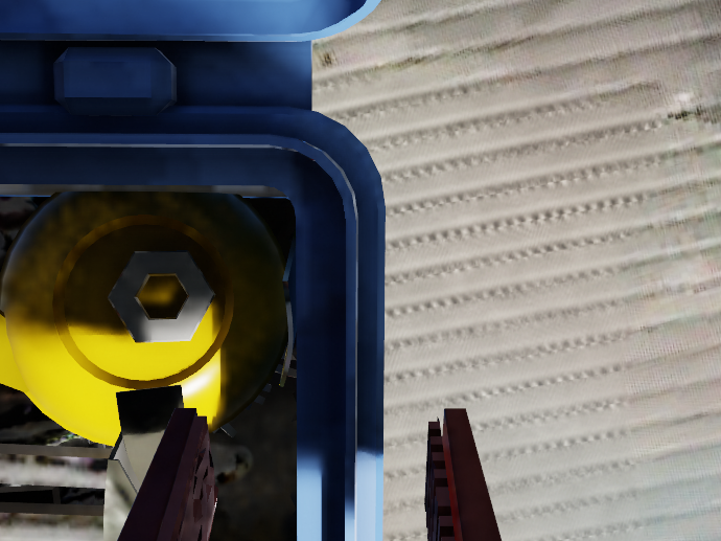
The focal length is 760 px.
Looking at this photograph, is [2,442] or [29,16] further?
[2,442]

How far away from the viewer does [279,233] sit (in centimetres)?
22.2

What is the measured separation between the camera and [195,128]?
0.475ft

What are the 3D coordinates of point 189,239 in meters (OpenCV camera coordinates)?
(-0.042, -0.008, 0.190)

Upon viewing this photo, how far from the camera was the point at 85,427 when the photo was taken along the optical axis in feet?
0.618

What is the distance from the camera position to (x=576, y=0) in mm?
253

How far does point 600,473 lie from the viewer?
273 millimetres

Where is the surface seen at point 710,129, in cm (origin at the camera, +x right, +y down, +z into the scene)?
(11.8, -4.8, 25.8)

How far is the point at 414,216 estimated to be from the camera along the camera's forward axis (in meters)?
0.262

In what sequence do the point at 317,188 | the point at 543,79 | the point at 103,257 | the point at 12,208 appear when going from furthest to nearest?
1. the point at 543,79
2. the point at 12,208
3. the point at 103,257
4. the point at 317,188

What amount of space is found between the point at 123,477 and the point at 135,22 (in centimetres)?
8.8

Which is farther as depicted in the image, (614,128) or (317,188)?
(614,128)

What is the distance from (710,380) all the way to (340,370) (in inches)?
6.95

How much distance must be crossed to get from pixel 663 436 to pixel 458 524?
18.1cm

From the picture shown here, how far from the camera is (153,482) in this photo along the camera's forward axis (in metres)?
0.122

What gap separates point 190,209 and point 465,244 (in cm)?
10.8

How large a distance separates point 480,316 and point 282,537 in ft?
0.322

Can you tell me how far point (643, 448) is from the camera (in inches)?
10.69

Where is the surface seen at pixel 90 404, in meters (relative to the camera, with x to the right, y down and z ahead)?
(-0.064, 0.031, 0.181)

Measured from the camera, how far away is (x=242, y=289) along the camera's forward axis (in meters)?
0.189

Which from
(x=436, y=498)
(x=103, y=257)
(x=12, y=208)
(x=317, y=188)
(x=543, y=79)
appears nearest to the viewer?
(x=436, y=498)

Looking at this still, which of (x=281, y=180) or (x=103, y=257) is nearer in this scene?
(x=281, y=180)
